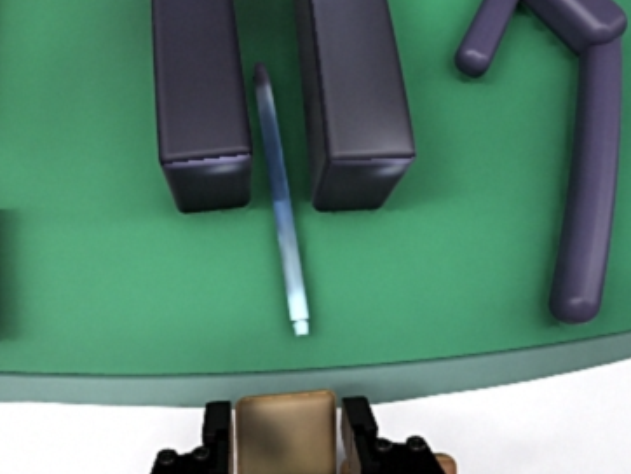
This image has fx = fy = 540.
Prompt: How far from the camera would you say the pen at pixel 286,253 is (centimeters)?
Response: 23.3 centimeters.

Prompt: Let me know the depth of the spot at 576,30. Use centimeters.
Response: 26.6 centimeters.

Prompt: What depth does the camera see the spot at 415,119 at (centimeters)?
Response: 26.5 centimeters.

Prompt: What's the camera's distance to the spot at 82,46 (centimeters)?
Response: 25.4 centimeters.

